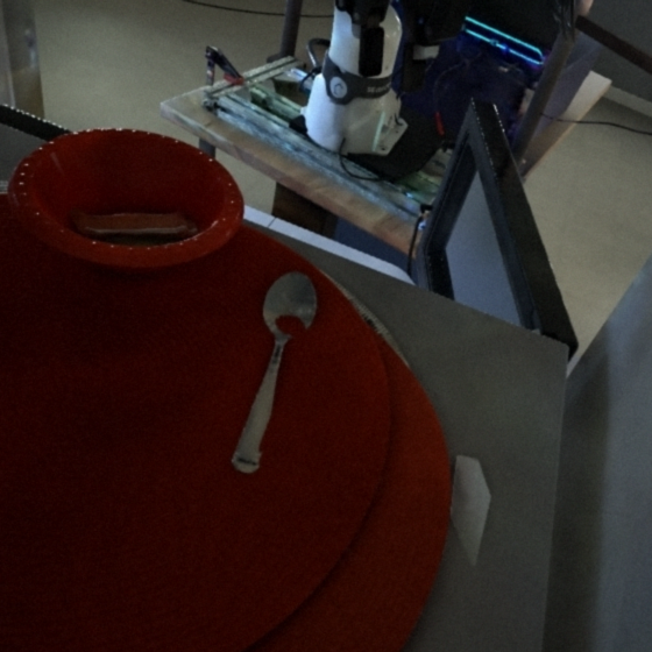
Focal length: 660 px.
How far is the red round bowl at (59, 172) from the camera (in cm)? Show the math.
True span ≈ 14.6 cm
Edges: (18, 163), (233, 234)
Apparent span = sqrt((233 - 18)^2 + (234 - 163)^2) = 226 px
Distance from the camera = focal length * true span / apparent span = 660 * 14.6 / 226 = 42.6 cm
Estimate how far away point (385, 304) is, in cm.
54.2
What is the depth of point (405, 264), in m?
1.894
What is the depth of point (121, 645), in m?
0.300
